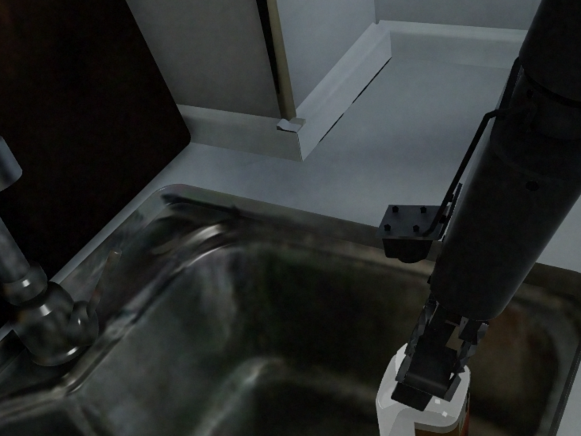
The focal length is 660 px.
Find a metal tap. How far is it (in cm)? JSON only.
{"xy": [53, 339], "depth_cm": 48.5}
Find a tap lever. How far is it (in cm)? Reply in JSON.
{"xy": [114, 253], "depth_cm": 47.0}
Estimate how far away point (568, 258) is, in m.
0.47
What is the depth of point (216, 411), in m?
0.65
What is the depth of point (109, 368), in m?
0.52
